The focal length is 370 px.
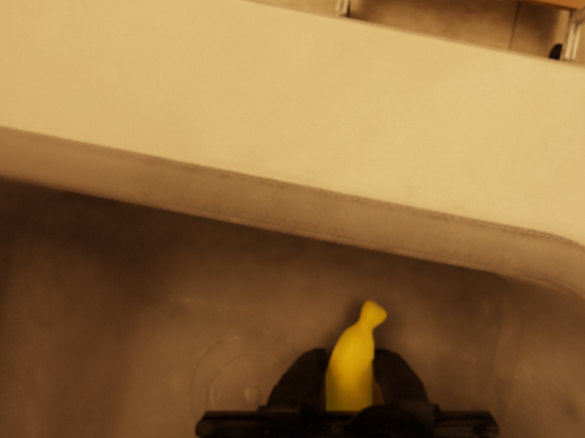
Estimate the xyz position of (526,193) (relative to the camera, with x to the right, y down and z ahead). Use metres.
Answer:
(0.066, -0.007, 0.095)

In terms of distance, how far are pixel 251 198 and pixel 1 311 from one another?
5.63 inches

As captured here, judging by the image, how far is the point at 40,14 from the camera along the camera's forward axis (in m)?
0.117

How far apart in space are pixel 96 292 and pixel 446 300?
0.533ft

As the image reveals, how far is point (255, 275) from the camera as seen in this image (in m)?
0.179

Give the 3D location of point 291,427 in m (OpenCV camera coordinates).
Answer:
(0.001, 0.066, 0.119)

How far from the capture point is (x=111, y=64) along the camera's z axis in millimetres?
114

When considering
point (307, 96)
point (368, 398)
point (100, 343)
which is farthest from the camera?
point (100, 343)

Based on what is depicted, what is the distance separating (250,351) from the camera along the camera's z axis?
0.180m

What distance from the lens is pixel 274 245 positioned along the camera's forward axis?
0.578 ft

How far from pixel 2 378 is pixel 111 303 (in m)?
0.053

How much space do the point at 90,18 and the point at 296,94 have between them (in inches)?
2.33

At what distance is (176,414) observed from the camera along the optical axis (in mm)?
186

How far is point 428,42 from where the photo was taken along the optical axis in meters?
0.099

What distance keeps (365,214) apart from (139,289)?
0.130 meters

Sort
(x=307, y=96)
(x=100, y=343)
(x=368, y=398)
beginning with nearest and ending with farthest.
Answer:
(x=307, y=96)
(x=368, y=398)
(x=100, y=343)

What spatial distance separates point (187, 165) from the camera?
0.107 meters

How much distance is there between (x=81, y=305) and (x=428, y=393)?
167 mm

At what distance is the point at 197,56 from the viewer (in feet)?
0.361

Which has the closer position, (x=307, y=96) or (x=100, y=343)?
(x=307, y=96)

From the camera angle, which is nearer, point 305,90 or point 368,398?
point 305,90

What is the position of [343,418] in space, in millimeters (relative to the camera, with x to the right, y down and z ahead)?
(19, 68, 124)

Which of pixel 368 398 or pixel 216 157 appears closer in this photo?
pixel 216 157
